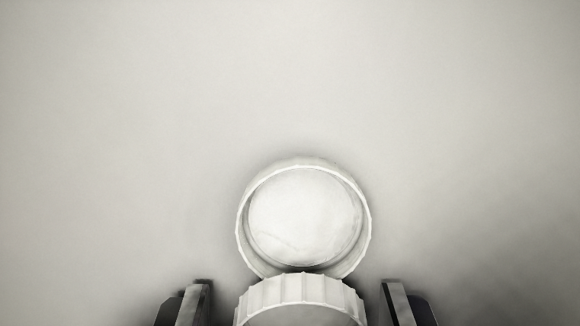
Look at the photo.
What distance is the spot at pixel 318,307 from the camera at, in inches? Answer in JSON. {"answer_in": 7.5}
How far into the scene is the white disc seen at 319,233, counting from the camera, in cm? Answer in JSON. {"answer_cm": 19.4}
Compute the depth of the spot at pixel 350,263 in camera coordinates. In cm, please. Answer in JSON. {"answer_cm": 18.8}
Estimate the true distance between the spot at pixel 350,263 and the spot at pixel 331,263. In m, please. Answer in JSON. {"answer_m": 0.010}
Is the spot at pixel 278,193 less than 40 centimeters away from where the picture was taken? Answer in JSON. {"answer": true}
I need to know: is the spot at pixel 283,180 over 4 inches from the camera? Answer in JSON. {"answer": true}
